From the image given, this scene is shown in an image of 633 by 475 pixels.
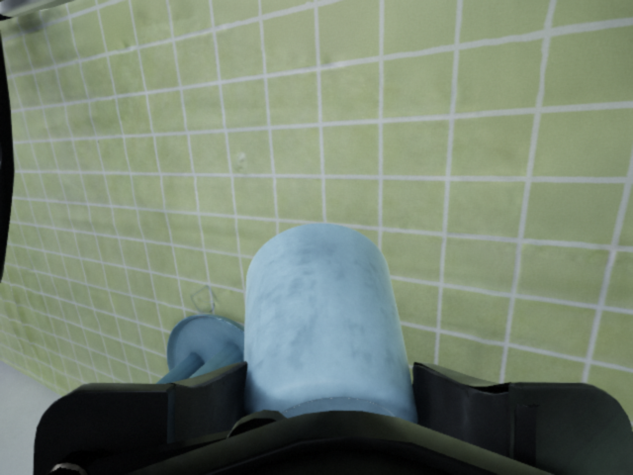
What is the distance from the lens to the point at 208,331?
1.278 ft

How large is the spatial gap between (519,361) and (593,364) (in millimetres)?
42

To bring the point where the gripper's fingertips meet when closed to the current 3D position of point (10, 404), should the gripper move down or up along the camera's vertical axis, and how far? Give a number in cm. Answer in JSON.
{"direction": "down", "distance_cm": 24.9}

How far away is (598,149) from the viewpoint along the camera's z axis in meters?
0.191

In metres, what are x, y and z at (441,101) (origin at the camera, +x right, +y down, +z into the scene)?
(0.081, -0.088, 0.220)

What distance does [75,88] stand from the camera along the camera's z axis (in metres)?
0.381

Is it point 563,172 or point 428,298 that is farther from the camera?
point 428,298

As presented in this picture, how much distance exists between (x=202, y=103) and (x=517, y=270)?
0.950ft

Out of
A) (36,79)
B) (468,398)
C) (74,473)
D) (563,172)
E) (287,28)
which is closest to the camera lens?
(74,473)

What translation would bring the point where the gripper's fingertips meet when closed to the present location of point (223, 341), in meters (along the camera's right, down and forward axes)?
(-0.110, 0.058, 0.253)

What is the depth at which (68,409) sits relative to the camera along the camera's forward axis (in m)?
0.062

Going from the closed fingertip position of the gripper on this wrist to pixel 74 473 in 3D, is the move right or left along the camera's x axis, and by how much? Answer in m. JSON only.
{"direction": "left", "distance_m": 0.043}

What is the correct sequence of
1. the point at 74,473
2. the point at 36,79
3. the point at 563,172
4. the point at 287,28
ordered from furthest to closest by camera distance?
1. the point at 36,79
2. the point at 287,28
3. the point at 563,172
4. the point at 74,473

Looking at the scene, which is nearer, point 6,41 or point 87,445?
point 87,445

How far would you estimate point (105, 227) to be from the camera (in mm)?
427

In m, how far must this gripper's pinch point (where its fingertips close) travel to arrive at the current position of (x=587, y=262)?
0.186

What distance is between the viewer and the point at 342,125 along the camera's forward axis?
9.99 inches

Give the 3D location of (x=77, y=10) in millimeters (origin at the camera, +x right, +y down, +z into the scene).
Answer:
(-243, -231, 345)

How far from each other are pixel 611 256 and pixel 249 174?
26.7 centimetres

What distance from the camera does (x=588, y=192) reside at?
0.651 feet

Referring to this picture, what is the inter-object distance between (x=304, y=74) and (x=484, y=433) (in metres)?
0.251

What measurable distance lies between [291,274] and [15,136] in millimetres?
543

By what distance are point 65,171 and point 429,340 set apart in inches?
18.66

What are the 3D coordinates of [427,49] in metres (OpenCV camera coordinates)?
(0.071, -0.119, 0.215)

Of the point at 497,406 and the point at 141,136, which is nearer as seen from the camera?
the point at 497,406

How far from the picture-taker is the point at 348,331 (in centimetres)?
11.1

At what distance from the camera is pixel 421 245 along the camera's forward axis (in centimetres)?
25.2
